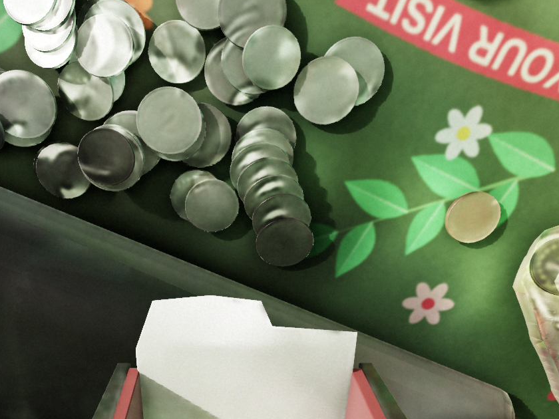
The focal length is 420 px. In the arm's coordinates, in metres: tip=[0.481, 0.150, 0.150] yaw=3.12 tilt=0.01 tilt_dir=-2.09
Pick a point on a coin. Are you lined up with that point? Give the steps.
Coin: at (283, 243)
Spot straight below the gripper: (235, 292)
Error right in the picture: about 0.021 m
Error up in the picture: about 0.020 m
Picture right, in the arm's axes = (cos(yaw), sin(yaw)) = (cos(3.12), sin(3.12)) = (-1.000, 0.022)
Picture up, in the arm's axes = (-sin(yaw), cos(yaw)) = (-0.022, -1.000)
Move = error right * picture right + error up * picture up = 0.021 * (-1.000, 0.022) + 0.020 * (-0.022, -1.000) = (-0.021, -0.020) m
Goal = tip + move = (0.481, 0.150) + (-0.021, -0.020) = (0.460, 0.130) m
Length of the move = sqrt((-0.021)^2 + (-0.020)^2) = 0.029 m
Lined up (within 0.02 m)? 0.029 >= 0.02, so no
